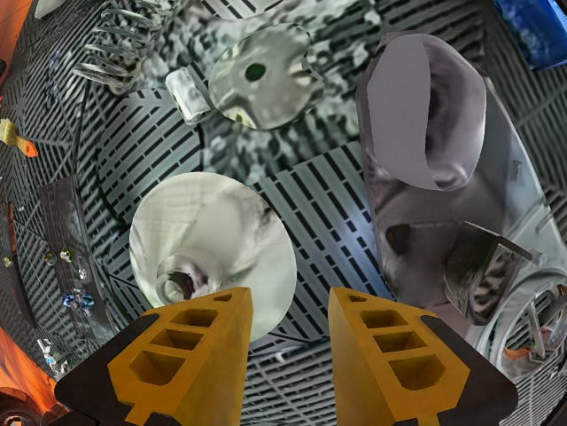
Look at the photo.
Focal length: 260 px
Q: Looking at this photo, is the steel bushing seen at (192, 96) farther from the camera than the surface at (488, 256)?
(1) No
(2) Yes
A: 2
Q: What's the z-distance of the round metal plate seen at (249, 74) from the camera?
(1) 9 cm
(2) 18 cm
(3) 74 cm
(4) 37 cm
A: 2
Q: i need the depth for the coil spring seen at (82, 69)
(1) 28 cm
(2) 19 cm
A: 2
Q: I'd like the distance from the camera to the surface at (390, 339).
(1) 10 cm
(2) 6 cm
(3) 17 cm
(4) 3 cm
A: 2
